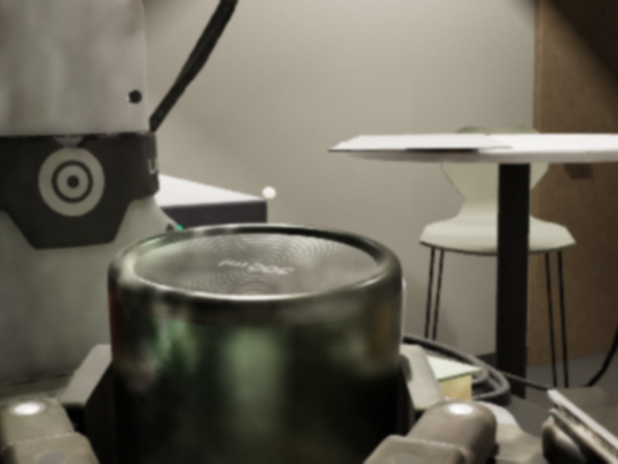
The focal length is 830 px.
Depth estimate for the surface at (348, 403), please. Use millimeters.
154 mm.
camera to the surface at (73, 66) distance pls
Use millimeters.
408 mm.
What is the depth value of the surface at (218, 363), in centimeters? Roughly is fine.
15 cm.
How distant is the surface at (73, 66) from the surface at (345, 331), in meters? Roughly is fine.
0.30 m.
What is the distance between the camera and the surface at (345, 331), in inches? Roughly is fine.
6 in.
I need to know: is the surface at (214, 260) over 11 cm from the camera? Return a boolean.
True
